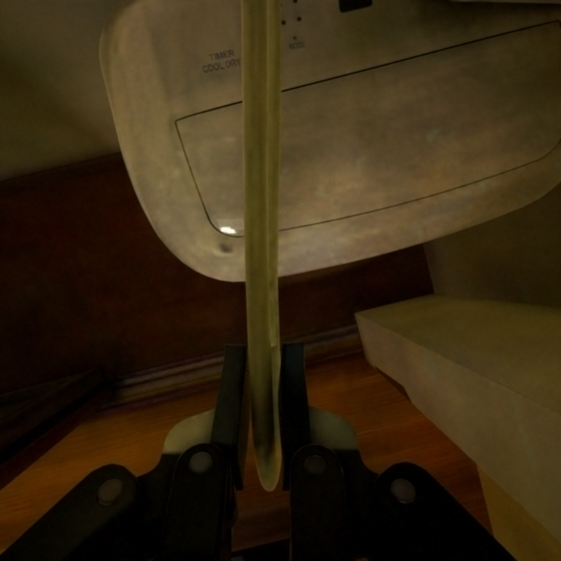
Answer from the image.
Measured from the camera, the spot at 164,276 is 1010 mm away.
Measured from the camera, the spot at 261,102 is 108 mm away.
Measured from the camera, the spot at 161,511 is 90 mm away.
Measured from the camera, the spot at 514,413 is 346 mm away.
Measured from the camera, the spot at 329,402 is 1016 mm away.
